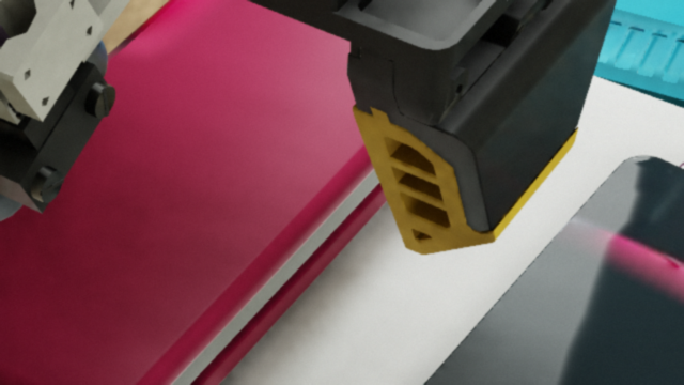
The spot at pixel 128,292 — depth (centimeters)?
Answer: 48.8 cm.
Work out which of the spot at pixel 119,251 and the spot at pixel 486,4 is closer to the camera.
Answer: The spot at pixel 486,4.
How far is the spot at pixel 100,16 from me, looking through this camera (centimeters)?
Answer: 39.6 cm.
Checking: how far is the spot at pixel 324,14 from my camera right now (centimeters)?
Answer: 42.0 cm.
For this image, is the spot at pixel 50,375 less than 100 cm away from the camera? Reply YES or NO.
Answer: YES.
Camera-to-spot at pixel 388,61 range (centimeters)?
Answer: 41.8 cm.
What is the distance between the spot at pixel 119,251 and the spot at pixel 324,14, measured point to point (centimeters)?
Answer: 9.9 cm.
